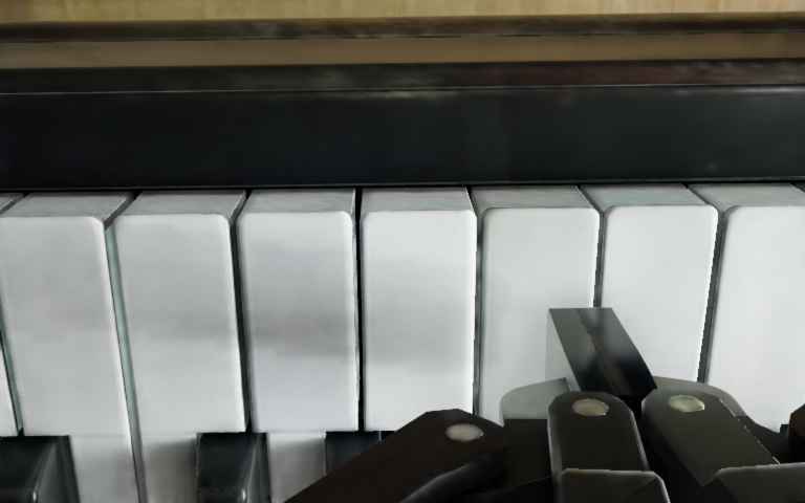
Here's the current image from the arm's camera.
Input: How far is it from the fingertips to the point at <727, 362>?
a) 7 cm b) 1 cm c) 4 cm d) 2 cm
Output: c) 4 cm
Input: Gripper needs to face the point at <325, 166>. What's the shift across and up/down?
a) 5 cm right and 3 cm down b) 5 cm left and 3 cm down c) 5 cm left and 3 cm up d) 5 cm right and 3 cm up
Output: c) 5 cm left and 3 cm up
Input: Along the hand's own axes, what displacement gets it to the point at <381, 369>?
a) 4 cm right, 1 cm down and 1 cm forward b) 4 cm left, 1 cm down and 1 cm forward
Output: b) 4 cm left, 1 cm down and 1 cm forward
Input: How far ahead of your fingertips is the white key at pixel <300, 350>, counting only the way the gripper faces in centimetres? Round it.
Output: 1 cm
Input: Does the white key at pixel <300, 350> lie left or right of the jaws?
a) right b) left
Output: b) left
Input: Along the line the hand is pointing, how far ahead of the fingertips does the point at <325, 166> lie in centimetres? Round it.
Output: 3 cm
